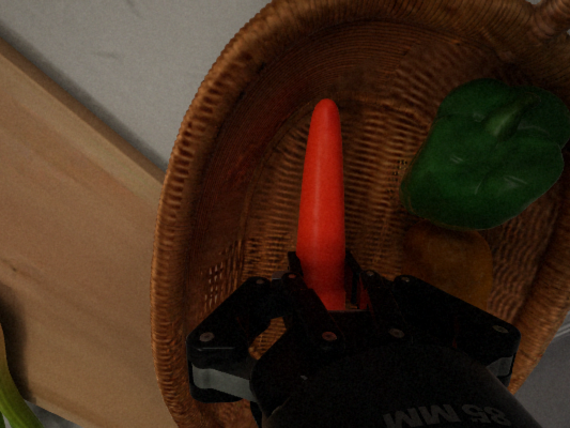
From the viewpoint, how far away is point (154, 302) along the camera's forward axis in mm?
164

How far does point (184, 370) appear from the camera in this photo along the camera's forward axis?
19.3cm

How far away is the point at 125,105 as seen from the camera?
214 mm

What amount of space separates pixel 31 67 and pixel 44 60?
0.034 ft

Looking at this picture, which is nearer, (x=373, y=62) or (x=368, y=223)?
(x=373, y=62)

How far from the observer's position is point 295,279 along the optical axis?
0.15 m

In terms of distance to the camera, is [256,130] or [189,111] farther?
[256,130]

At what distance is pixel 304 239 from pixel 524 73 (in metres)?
0.15

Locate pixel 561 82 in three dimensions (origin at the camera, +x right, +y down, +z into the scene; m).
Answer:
(0.138, -0.065, 0.138)

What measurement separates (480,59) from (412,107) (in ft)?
0.16

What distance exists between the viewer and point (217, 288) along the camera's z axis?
22.5cm

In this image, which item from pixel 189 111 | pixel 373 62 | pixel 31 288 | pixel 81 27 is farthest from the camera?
pixel 31 288

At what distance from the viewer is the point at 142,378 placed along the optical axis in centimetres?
32.1

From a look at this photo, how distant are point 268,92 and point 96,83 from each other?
5.54 inches

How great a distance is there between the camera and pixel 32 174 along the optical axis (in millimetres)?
220

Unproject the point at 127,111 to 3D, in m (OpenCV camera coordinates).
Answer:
(-0.120, -0.078, 0.216)

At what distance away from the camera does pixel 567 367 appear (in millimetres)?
334
